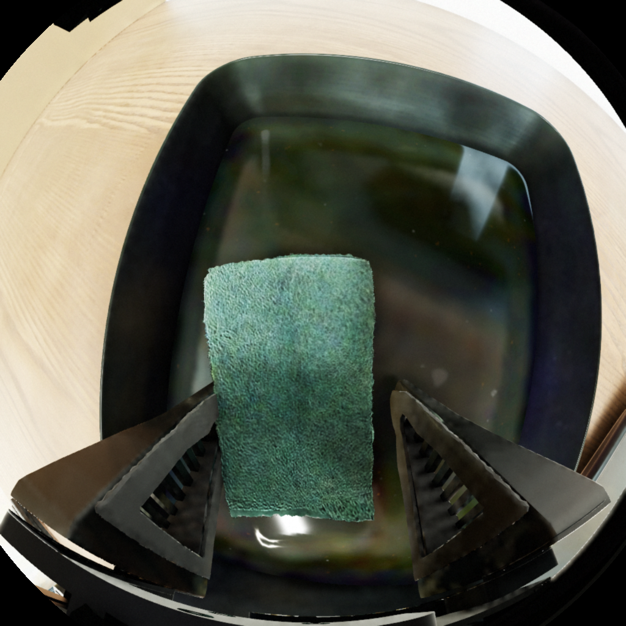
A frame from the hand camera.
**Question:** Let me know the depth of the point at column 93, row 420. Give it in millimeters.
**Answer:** Around 115 millimeters

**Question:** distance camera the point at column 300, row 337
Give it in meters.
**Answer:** Around 0.082 meters

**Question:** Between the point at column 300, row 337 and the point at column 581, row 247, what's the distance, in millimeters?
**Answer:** Around 127 millimeters

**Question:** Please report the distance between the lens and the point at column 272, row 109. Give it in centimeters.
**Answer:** Around 11.5 centimeters

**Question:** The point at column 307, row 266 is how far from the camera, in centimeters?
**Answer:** Around 8.5 centimeters

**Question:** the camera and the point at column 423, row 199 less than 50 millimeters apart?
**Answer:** No

